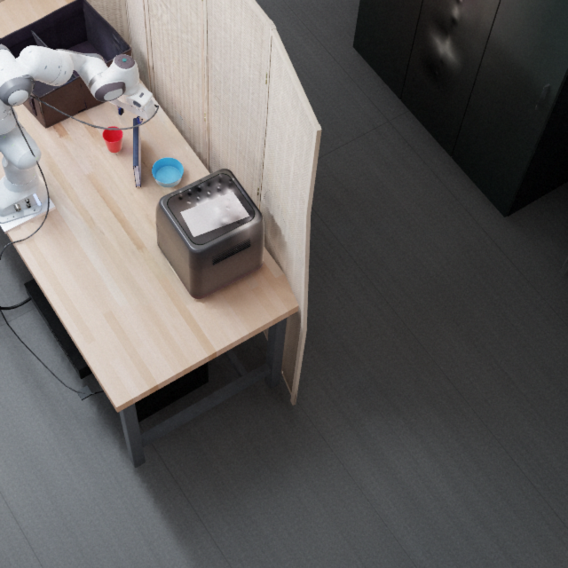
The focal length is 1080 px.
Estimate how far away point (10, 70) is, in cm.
334.3
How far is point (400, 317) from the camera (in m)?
4.696
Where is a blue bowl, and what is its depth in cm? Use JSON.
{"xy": [166, 166], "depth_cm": 407.1}
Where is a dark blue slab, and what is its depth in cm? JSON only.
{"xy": [137, 161], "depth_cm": 390.6}
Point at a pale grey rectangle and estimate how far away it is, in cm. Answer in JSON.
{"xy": [205, 213], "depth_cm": 360.2}
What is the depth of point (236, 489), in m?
4.283
